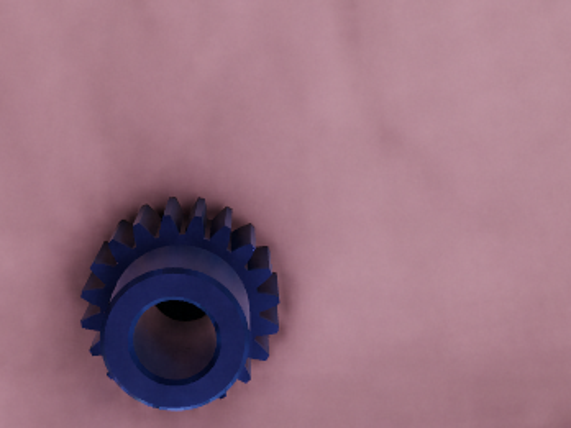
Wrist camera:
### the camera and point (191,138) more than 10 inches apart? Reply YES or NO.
NO

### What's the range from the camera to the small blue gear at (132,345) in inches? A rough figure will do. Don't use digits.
Five inches

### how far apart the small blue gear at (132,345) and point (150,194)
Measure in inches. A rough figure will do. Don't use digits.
One inch

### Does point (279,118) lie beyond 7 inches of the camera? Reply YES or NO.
NO

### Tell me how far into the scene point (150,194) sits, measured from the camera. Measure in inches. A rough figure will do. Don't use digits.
Five inches

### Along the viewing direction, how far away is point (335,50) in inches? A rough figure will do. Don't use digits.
Five inches

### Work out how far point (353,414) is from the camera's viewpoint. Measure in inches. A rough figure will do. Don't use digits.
Six inches

